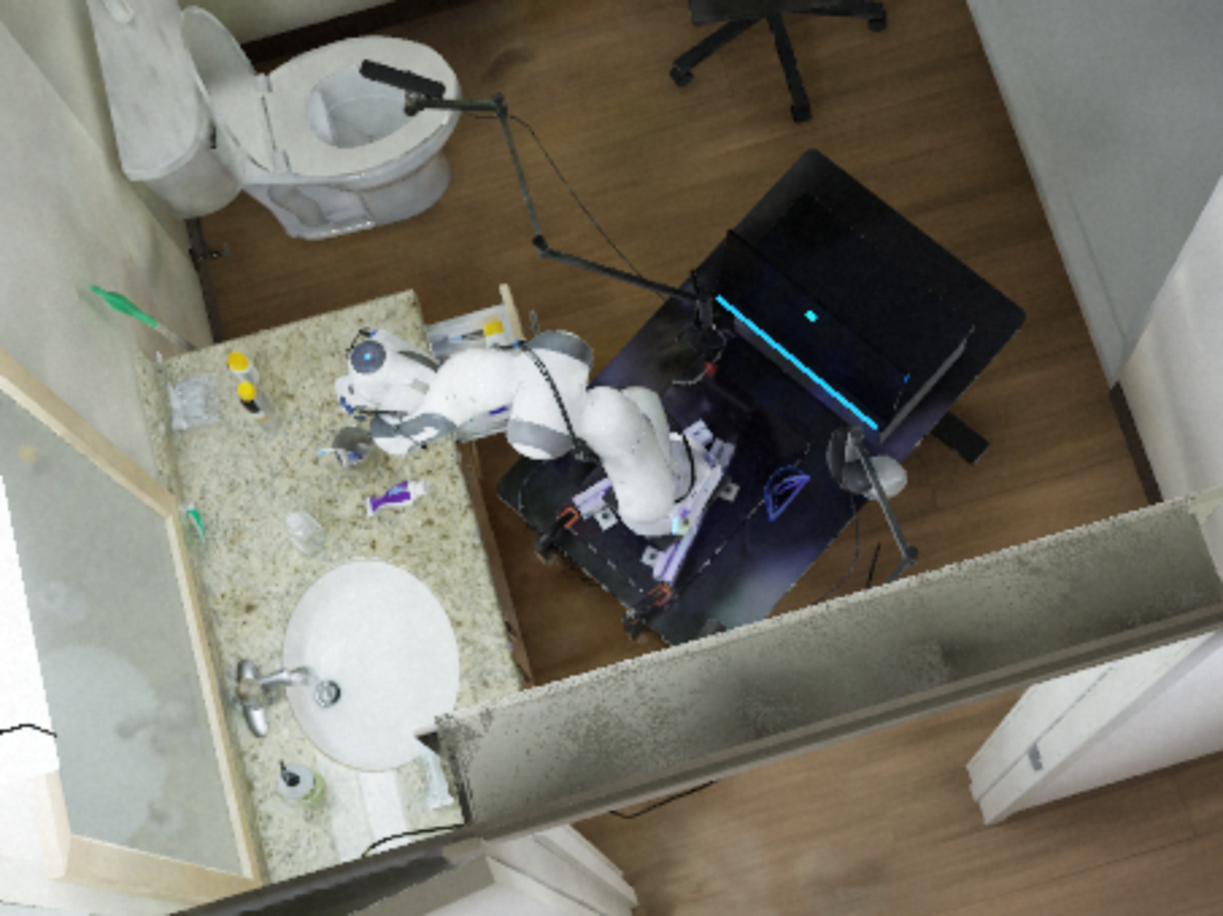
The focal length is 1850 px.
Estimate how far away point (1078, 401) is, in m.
4.548
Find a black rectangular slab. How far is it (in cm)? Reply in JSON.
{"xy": [800, 303], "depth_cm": 355.8}
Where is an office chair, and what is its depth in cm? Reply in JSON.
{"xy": [759, 9], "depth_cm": 435.8}
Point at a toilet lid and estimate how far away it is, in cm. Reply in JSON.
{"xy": [206, 41], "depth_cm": 411.0}
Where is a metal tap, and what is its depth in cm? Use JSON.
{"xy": [306, 676], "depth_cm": 352.8}
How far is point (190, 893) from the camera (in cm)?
296.3
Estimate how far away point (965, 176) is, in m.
4.712
